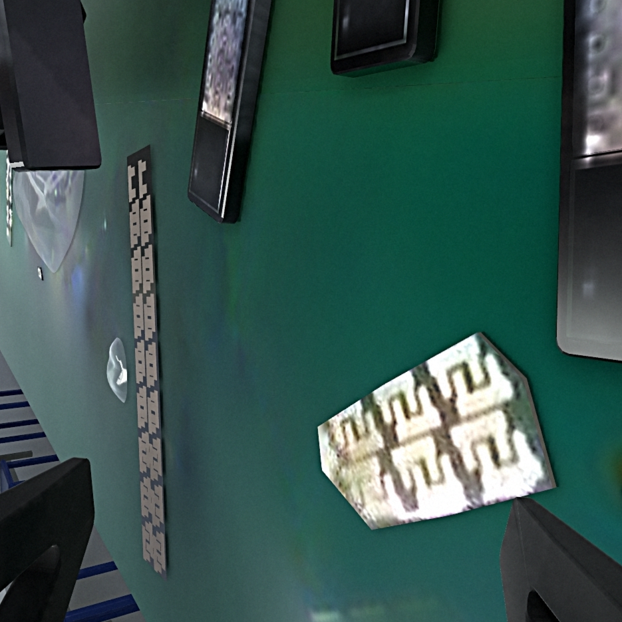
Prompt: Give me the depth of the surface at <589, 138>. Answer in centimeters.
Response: I'd say 17.8 centimeters.

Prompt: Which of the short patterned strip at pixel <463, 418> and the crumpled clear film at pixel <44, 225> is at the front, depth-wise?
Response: The short patterned strip sits closer.

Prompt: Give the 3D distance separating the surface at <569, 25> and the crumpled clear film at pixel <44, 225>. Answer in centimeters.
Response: Around 65.3 centimeters, point to point.

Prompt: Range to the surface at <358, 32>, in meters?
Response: That's 0.258 meters.

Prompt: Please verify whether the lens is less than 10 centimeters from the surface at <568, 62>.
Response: No

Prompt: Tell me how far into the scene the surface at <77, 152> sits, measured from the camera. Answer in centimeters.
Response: It's roughly 33.6 centimeters from the lens.

